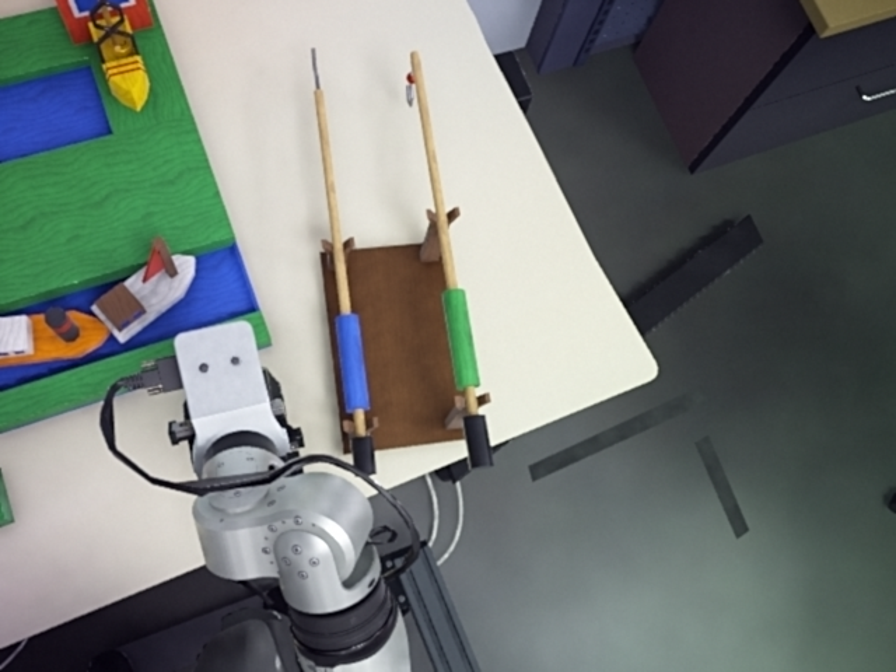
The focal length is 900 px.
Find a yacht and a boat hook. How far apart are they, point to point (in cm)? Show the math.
Yacht: at (115, 305), depth ≈ 73.5 cm
Boat hook: at (346, 349), depth ≈ 73.2 cm
Offset in the image plane ≈ 19.2 cm
Depth offset = 73.5 − 73.2 = 0.3 cm
Total distance = √(offset in the image plane² + depth offset²) = √(19.2² + 0.3²) = 19.2 cm
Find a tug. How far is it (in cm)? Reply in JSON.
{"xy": [53, 324], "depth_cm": 69.7}
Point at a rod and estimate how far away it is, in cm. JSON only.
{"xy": [465, 340], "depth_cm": 70.0}
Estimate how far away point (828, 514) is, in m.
1.64
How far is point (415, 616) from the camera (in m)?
1.36
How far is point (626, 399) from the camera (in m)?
1.65
